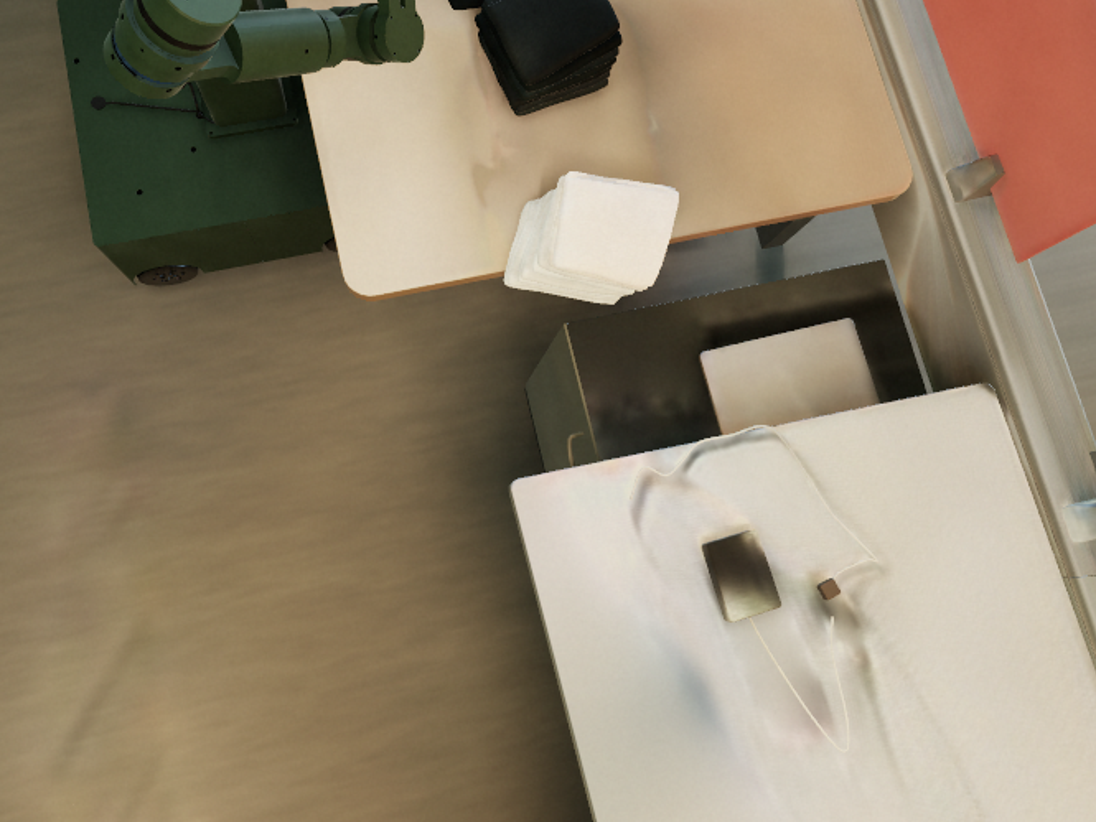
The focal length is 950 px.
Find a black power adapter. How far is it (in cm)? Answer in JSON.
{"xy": [739, 597], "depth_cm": 132.1}
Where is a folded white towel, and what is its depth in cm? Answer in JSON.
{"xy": [594, 223], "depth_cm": 136.9}
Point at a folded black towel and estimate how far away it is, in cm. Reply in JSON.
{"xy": [543, 15], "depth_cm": 143.9}
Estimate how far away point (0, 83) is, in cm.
220.0
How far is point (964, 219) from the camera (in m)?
1.48
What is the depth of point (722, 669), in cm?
132.8
